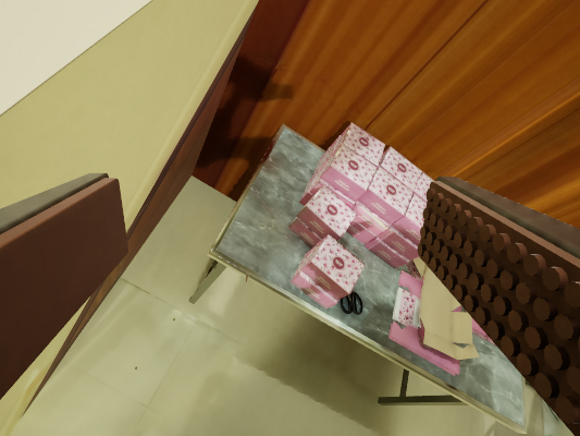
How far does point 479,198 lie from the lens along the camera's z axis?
0.07 metres

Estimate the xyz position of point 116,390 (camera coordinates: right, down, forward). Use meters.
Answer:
(-0.681, 0.677, 1.367)

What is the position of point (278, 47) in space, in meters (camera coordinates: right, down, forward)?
(-0.043, -0.575, 1.207)

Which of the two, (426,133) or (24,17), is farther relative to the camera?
(426,133)

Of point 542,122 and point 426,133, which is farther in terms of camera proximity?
point 426,133

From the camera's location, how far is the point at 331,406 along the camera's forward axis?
171.9 centimetres

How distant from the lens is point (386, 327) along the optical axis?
1180mm

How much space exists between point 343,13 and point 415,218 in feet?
2.14

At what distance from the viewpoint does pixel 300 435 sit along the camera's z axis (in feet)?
5.25

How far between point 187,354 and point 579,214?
1.61 metres

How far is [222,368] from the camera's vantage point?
1.57 metres

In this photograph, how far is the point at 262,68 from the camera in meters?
1.28

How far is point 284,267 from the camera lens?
111.1cm

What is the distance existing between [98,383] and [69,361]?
0.463ft

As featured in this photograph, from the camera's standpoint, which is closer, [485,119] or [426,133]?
[485,119]

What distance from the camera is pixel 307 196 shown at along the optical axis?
3.962 ft

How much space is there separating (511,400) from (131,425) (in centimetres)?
138.5

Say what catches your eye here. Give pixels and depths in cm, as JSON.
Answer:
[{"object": "box", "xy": [303, 285], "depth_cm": 107.0}]
